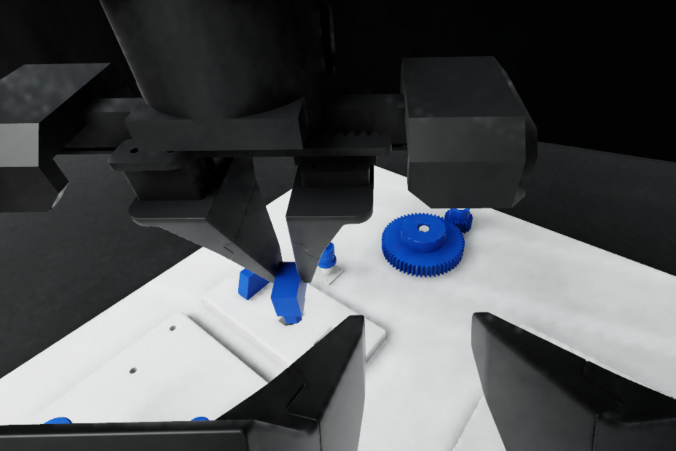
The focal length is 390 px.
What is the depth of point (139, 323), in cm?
25.8
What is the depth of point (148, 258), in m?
0.31
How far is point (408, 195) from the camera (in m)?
0.36
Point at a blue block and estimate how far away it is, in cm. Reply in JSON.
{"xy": [285, 277], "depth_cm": 18.8}
